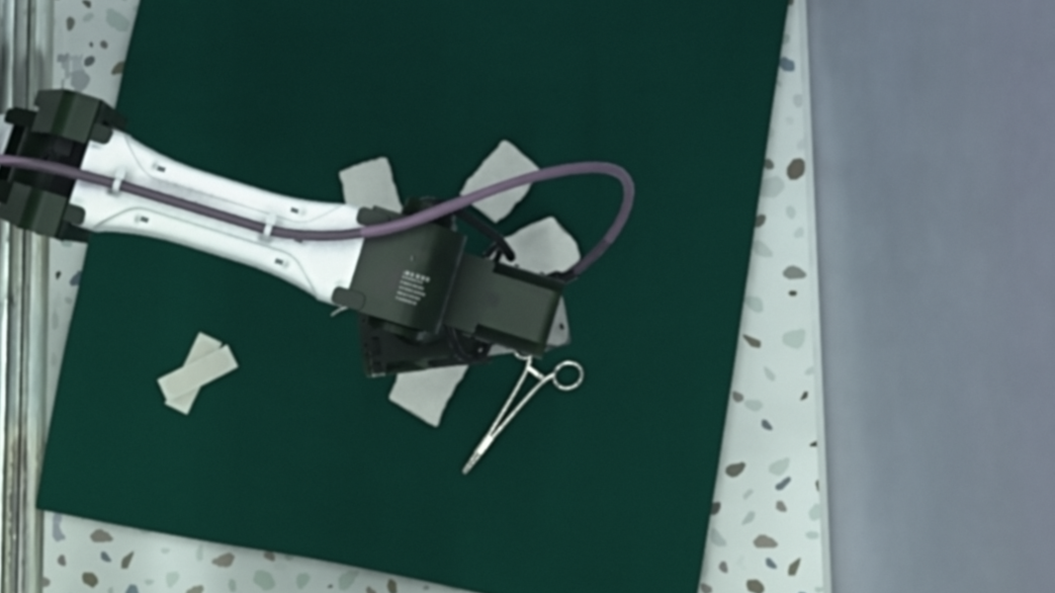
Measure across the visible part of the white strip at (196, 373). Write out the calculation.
Actual size ~ 7.1 cm
Edge pixels: (163, 390), (232, 356)
Size in the image = sqrt((232 - 163)**2 + (390 - 356)**2) = 77 px
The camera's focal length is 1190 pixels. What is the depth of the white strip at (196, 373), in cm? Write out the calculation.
Depth = focal length * actual size / size in the image = 1190 * 7.1 / 77 = 109.7 cm
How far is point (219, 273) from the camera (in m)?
1.10
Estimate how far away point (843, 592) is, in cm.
101.9
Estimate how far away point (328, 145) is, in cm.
110.9
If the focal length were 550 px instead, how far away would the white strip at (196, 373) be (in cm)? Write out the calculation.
Depth = focal length * actual size / size in the image = 550 * 7.1 / 77 = 50.7 cm
